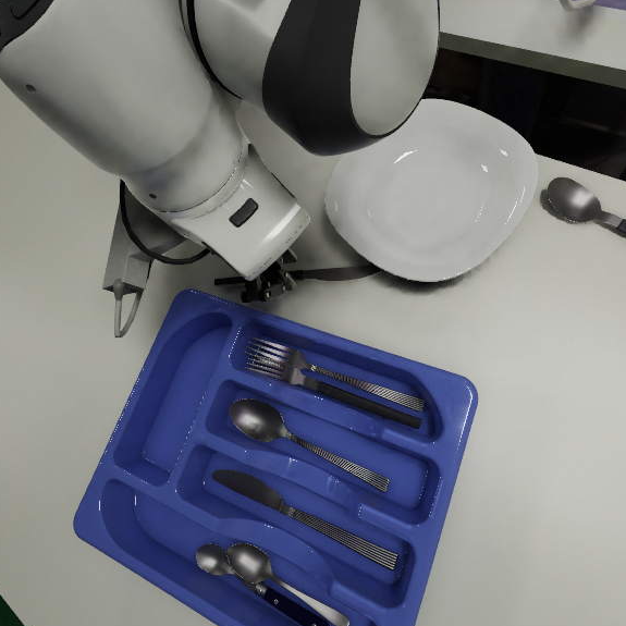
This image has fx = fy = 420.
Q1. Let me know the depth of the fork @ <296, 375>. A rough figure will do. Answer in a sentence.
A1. The photo places the fork @ <296, 375> at a depth of 46 cm.

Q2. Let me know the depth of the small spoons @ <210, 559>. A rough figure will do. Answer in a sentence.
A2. The photo places the small spoons @ <210, 559> at a depth of 44 cm.

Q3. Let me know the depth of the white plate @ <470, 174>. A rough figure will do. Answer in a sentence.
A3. The photo places the white plate @ <470, 174> at a depth of 47 cm.

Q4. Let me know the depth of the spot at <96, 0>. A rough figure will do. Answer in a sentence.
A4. The photo places the spot at <96, 0> at a depth of 17 cm.

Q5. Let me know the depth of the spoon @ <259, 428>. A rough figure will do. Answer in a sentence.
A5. The photo places the spoon @ <259, 428> at a depth of 46 cm.

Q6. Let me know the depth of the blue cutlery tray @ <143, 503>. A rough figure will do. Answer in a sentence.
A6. The photo places the blue cutlery tray @ <143, 503> at a depth of 48 cm.

